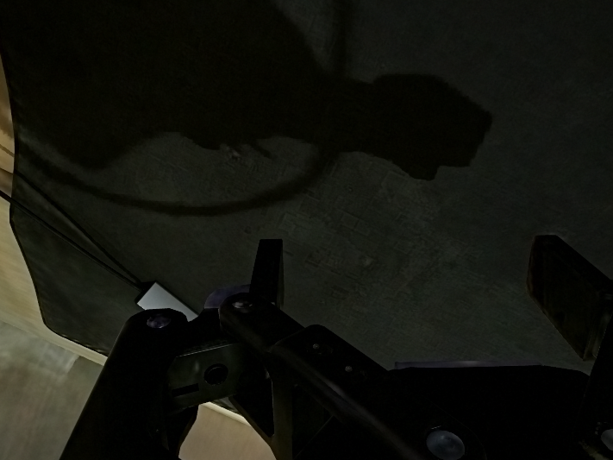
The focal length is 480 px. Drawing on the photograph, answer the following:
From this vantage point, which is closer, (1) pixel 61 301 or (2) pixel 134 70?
(2) pixel 134 70

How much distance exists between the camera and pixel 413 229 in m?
0.247

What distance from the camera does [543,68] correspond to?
168mm

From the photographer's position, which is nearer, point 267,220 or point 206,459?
point 267,220

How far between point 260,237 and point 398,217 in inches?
3.37

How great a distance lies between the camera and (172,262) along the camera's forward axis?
31.2cm

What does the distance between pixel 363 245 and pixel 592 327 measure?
14.9 cm

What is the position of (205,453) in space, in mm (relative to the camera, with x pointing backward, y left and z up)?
(-484, 100, -221)

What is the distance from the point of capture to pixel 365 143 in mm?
215

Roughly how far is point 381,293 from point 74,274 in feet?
0.746

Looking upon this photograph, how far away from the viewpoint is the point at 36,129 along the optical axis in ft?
0.899

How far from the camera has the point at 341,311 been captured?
306 millimetres

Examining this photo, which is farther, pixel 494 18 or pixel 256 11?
pixel 256 11

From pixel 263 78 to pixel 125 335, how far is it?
0.448ft

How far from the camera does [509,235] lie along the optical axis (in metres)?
0.230

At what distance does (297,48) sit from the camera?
0.190 metres

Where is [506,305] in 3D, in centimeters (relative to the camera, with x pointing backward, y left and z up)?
(-26.9, -11.2, -4.2)

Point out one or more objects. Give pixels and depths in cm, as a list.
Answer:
- black cable [153, 298]: 32.7 cm
